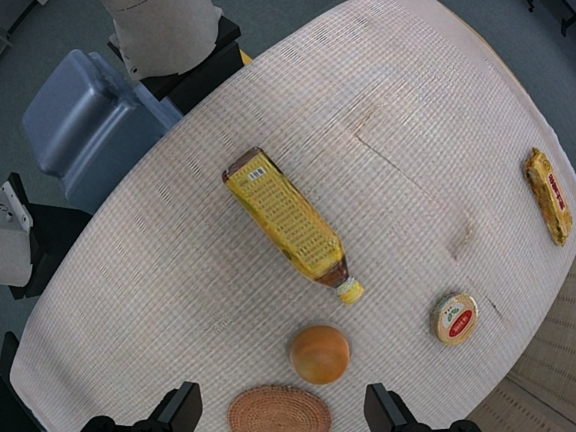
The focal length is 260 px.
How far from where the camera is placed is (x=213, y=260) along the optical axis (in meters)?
0.323

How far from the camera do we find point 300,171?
0.330m

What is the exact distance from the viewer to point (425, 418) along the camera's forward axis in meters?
0.305

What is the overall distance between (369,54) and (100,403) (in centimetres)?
77.8

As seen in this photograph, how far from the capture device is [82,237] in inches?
12.77

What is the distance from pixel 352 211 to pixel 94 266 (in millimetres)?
395

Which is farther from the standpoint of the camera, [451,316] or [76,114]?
[76,114]

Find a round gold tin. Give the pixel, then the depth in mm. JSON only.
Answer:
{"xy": [452, 328], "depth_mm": 293}

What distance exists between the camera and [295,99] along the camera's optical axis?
13.24 inches

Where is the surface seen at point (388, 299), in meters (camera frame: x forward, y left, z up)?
(0.319, -0.135, -0.113)

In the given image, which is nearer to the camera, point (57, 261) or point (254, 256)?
point (254, 256)

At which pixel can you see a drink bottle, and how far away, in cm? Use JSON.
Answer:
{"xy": [259, 188], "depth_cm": 27.0}

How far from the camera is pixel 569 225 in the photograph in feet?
0.937

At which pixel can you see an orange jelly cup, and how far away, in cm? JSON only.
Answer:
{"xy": [327, 358], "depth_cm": 26.6}

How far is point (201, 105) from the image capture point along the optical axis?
13.24 inches

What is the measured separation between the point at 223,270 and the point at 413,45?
1.555 feet

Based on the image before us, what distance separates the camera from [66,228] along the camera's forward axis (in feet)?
1.389

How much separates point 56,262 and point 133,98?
1.173ft

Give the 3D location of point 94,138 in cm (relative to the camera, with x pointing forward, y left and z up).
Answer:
(39.0, 37.7, 15.1)

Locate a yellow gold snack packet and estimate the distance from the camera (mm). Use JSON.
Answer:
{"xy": [562, 219], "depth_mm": 286}

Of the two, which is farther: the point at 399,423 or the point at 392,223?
the point at 392,223
